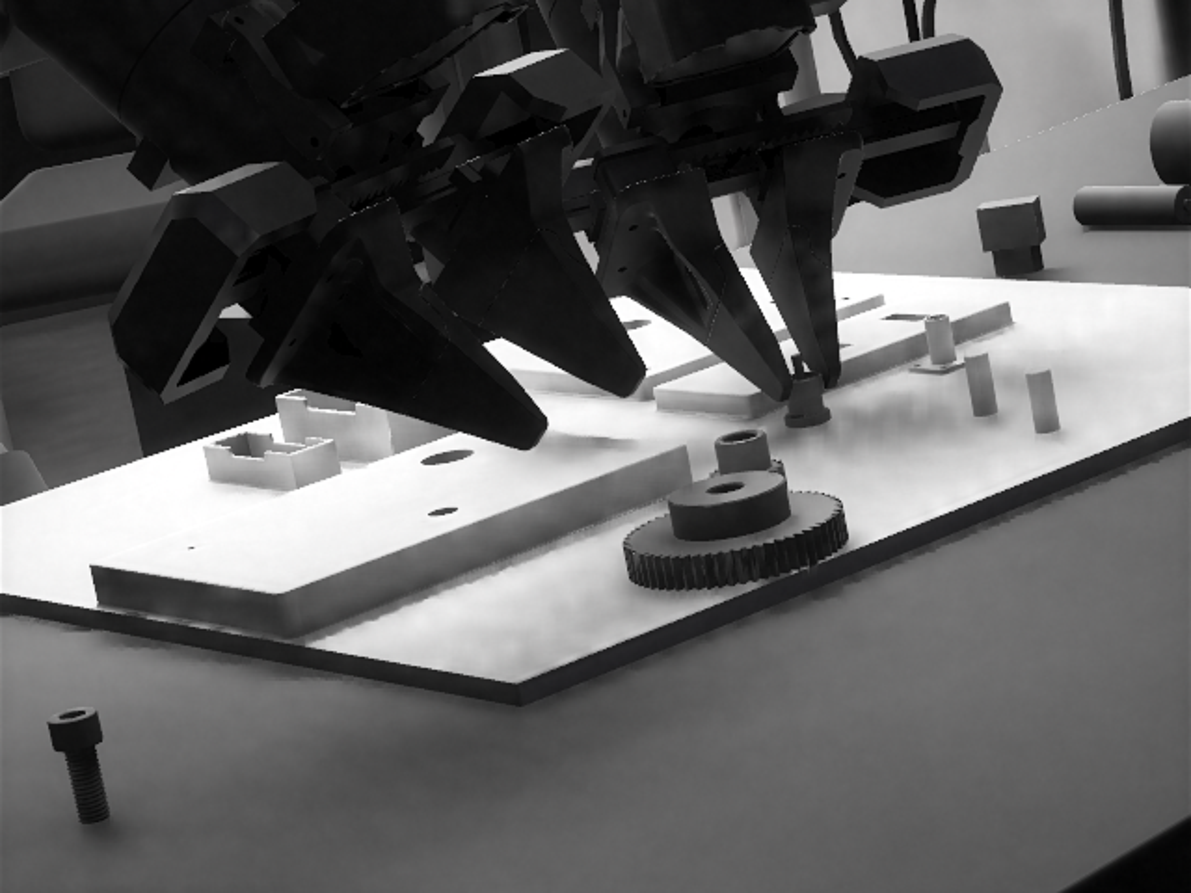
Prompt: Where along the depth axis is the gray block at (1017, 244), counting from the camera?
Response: ~5.0ft.

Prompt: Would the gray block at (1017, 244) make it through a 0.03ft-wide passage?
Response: No.

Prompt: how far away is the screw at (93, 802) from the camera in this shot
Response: ~3.5ft.

